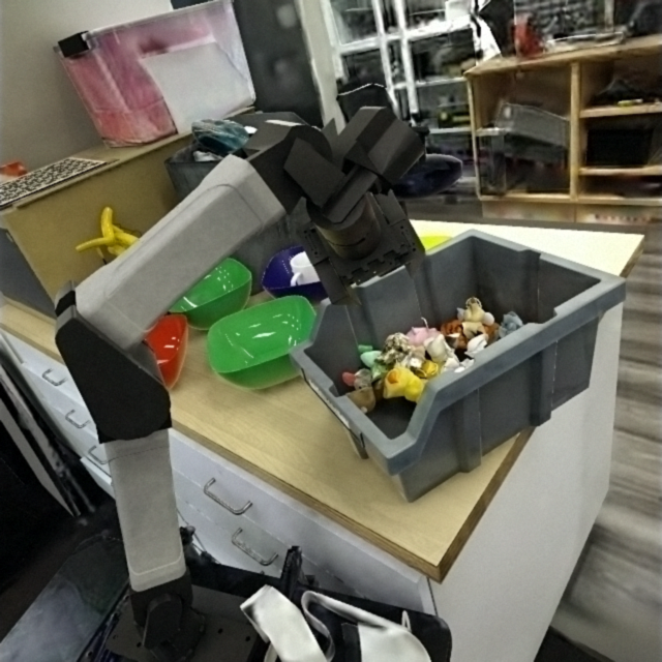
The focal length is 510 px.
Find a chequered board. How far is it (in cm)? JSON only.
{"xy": [38, 183], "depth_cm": 117.7}
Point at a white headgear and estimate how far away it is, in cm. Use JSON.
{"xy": [293, 644], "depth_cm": 47.8}
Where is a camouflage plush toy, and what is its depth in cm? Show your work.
Position in the image: (394, 352)
Edges: (383, 345), (421, 367)
Size in the image = √((421 - 383)² + (367 - 345)²) = 44 px
Physical size ≈ 6.5 cm
Distance = focal length · physical size / size in the image = 510 · 6.5 / 44 = 75.3 cm
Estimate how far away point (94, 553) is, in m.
0.813
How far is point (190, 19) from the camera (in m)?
1.307
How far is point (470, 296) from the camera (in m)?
0.838
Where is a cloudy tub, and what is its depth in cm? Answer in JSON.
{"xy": [129, 63], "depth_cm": 122.0}
